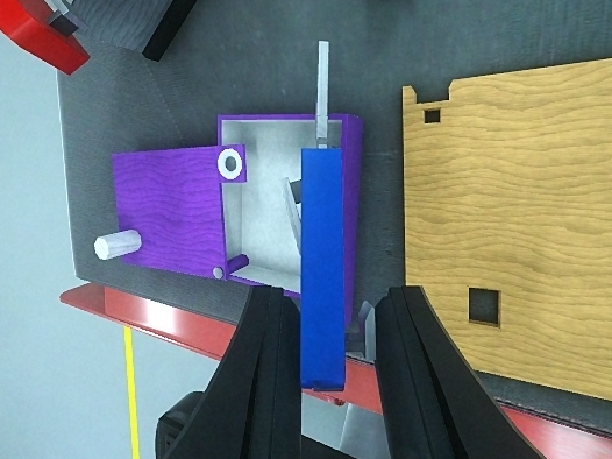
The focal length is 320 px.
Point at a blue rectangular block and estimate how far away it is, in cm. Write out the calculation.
Pixel: (320, 359)
Opposite edges: (316, 147), (342, 391)
Span in the image = sqrt((342 - 316)^2 + (391 - 147)^2) = 245 px
Real span: about 6.7 cm
Distance from the camera = focal length * real span / span in the image = 320 * 6.7 / 245 = 8.8 cm
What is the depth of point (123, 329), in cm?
166.2
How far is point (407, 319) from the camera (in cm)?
9.7
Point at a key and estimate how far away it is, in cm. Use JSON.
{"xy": [319, 106], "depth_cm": 11.4}
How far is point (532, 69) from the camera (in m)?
0.152
